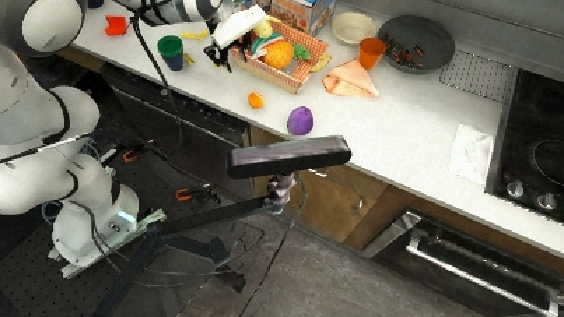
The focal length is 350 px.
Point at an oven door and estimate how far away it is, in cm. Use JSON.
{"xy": [434, 267], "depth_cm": 126.4}
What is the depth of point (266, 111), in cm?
106.5
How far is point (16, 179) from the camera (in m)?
0.552
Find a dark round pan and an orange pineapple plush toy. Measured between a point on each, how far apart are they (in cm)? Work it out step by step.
Dark round pan: at (421, 32), depth: about 121.1 cm
Orange pineapple plush toy: at (277, 52), depth: about 105.1 cm
Difference in the image plane: about 52.7 cm
Depth difference = 121.1 - 105.1 = 16.0 cm
Straight-line distance = sqrt(difference in the image plane^2 + depth difference^2) = sqrt(52.7^2 + 16.0^2) = 55.1 cm
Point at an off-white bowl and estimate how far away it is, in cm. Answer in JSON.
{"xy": [358, 27], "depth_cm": 123.0}
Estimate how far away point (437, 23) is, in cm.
119.3
